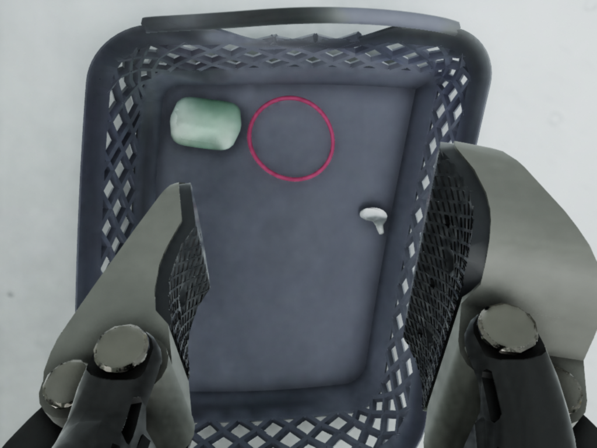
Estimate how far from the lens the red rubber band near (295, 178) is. Roughly 278 millimeters.
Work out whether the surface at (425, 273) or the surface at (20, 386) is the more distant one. The surface at (20, 386).
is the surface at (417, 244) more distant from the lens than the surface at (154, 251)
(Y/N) Y.
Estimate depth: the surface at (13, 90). Roughly 270 millimeters.
